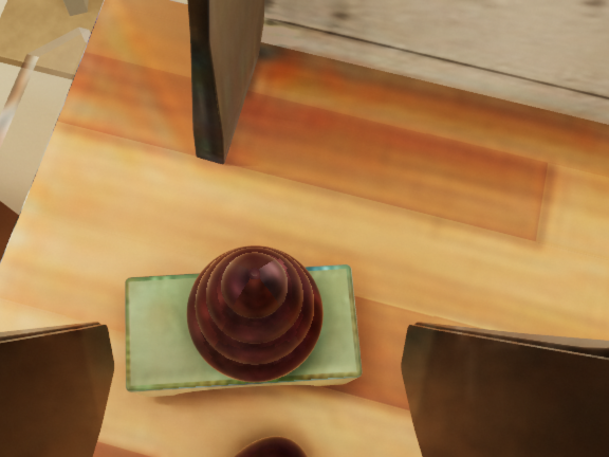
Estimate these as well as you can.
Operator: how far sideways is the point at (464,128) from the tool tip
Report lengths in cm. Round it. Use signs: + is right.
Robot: 7
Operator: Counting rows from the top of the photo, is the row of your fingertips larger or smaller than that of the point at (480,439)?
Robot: smaller
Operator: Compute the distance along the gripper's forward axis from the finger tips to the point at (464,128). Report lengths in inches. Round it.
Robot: 4
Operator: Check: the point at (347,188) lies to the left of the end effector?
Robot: no
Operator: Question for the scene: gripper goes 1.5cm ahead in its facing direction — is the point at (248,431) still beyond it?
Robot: yes
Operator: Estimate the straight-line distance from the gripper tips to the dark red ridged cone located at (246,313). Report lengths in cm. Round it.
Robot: 1
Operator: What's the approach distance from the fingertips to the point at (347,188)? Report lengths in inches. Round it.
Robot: 4
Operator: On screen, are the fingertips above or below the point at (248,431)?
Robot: above
